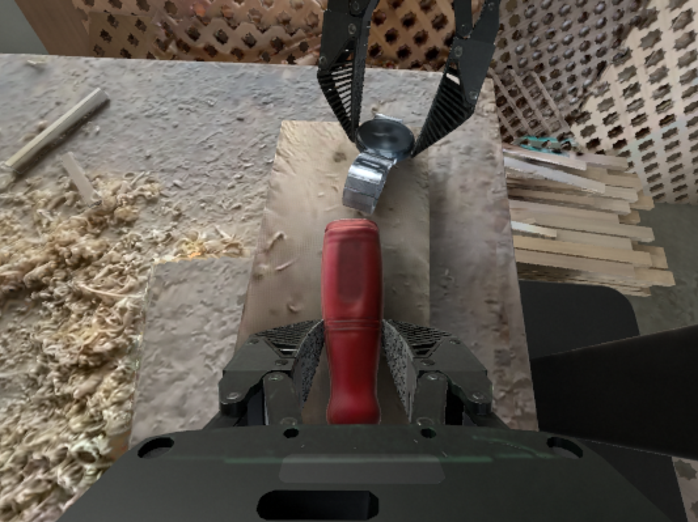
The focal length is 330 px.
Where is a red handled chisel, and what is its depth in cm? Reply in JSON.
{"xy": [355, 353], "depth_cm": 16.7}
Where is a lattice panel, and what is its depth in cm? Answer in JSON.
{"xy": [185, 7], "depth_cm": 106.0}
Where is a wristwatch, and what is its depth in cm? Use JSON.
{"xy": [368, 177], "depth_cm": 20.2}
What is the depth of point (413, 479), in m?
0.05
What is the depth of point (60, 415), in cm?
21.5
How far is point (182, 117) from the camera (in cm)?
31.6
